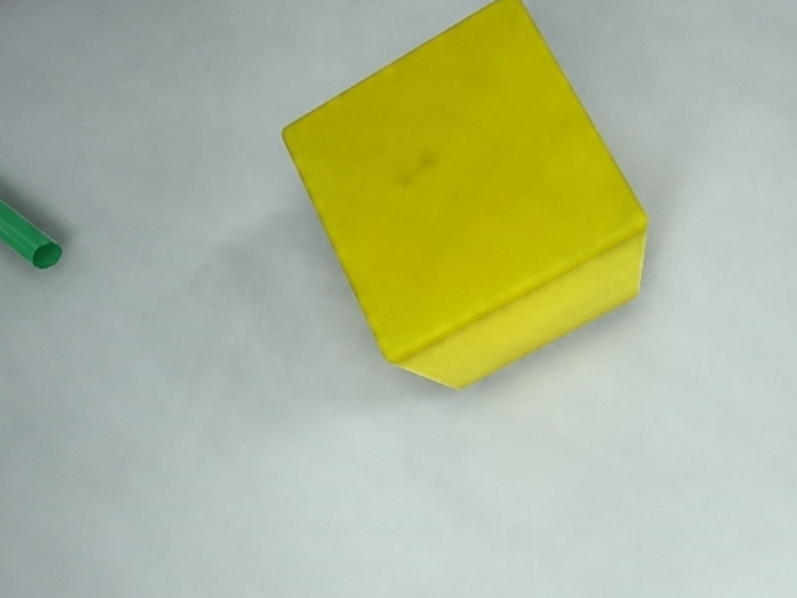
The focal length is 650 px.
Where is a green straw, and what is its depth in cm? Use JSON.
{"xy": [21, 243], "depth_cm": 17.7}
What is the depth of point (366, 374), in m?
0.162
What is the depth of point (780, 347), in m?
0.144
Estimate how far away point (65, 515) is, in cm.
17.3
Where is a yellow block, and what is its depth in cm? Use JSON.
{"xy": [508, 238], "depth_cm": 10.6}
